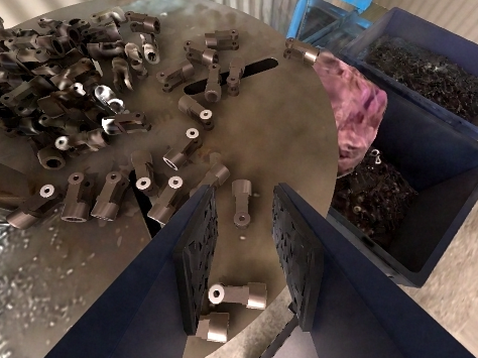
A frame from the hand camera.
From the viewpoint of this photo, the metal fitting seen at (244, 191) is 12.8cm away.
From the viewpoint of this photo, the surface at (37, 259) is 12.6cm away.
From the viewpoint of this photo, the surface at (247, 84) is 17.8cm away.
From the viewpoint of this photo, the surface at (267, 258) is 12.5cm away.
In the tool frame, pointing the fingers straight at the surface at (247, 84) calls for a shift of 0.5cm to the right and 7.7cm up.
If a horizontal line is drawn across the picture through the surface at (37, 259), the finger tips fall above it.
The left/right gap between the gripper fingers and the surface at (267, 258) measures 1.6cm to the right.
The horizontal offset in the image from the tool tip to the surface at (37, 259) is 13.6cm to the left.
